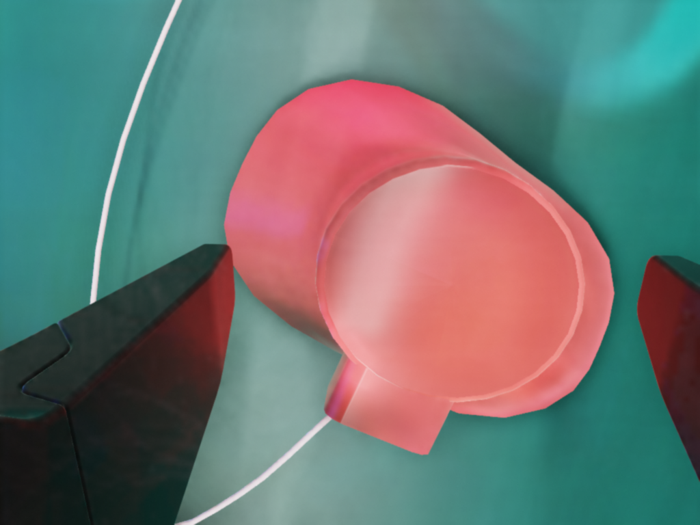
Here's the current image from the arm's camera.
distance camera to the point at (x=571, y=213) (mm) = 145
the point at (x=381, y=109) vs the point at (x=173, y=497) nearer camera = point at (x=173, y=497)
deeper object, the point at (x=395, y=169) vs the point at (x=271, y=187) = point at (x=271, y=187)
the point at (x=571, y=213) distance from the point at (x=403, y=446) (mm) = 61
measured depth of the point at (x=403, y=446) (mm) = 114
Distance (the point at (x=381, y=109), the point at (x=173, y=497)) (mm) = 80
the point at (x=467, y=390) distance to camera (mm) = 113
